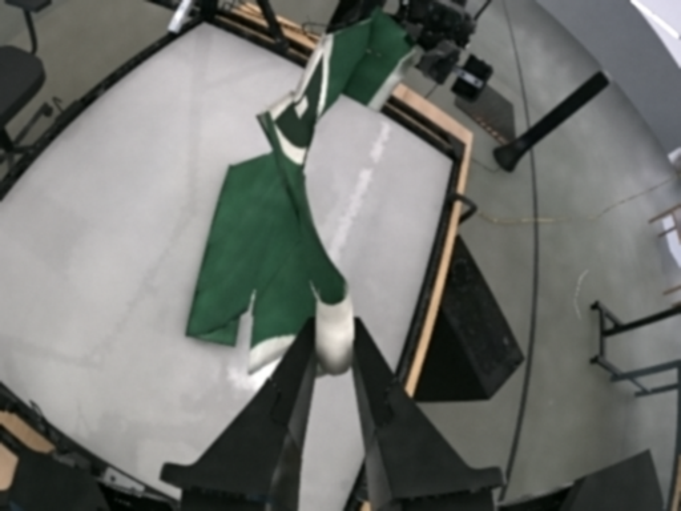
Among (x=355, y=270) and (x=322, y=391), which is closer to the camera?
(x=322, y=391)

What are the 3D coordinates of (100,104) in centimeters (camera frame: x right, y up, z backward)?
(-45.7, 28.7, -49.0)

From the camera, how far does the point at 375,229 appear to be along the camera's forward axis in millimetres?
618

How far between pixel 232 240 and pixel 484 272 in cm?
165.5

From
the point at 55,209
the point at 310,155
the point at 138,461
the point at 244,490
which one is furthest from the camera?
the point at 310,155

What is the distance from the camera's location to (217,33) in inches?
26.21

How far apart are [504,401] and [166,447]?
167.5 cm

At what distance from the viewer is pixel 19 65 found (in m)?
0.687

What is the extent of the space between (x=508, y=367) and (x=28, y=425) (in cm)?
117.1

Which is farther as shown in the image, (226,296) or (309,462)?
(309,462)

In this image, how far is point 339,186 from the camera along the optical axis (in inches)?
24.52

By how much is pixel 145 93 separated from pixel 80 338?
0.463 metres

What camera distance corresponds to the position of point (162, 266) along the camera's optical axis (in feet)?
1.471

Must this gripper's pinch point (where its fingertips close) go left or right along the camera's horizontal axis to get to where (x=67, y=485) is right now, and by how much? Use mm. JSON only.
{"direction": "left", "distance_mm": 66}

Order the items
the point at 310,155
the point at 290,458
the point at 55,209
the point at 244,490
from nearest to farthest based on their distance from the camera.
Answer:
the point at 244,490 → the point at 290,458 → the point at 55,209 → the point at 310,155

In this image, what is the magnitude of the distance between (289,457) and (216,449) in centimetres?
2.1

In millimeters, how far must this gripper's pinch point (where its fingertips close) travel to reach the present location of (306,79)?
223

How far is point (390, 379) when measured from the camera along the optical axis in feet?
0.307

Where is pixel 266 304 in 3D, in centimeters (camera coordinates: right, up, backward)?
(-4.6, -3.0, -20.5)

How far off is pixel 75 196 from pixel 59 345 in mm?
235

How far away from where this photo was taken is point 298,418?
9.1 cm

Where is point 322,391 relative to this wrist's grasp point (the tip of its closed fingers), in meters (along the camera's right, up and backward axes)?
(-0.024, -0.176, -0.344)

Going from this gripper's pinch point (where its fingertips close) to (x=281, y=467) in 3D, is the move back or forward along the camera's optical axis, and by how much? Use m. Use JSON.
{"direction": "back", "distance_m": 0.058}

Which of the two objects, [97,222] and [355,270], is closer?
[97,222]

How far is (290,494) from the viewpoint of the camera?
8.4 cm

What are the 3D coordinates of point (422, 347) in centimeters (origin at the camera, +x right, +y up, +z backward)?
(14.3, -16.1, -56.7)

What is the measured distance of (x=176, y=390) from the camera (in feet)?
1.296
